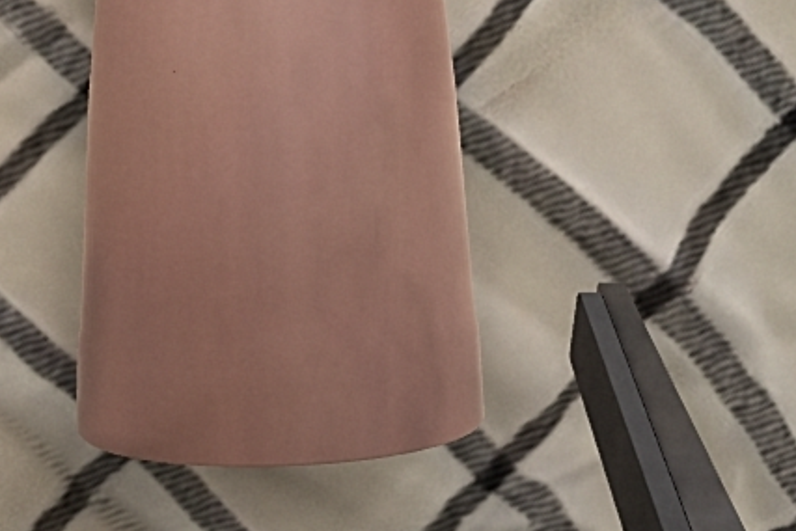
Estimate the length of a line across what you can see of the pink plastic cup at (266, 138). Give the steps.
Physical size: about 6.4 cm
Edge pixels: (87, 138), (459, 138)
Size in the image = 459 - 87 = 372 px
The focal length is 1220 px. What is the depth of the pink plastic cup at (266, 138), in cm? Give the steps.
Distance from the camera = focal length * physical size / size in the image = 1220 * 6.4 / 372 = 21.0 cm
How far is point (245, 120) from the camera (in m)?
0.192
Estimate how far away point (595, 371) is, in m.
0.156
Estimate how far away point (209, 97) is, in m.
0.193
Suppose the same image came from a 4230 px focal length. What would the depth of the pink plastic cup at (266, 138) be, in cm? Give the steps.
Distance from the camera = focal length * physical size / size in the image = 4230 * 6.4 / 372 = 72.8 cm
